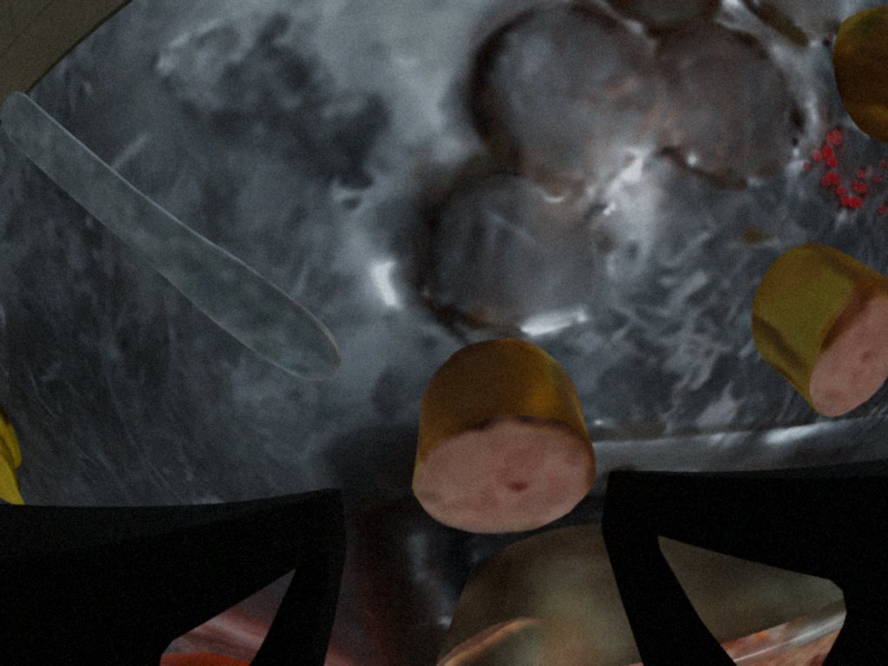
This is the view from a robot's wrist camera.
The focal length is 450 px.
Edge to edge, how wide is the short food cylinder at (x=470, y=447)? 3.3cm
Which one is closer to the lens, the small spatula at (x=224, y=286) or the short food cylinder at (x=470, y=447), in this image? the short food cylinder
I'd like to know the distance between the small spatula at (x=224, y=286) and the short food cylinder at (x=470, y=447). 7.0cm
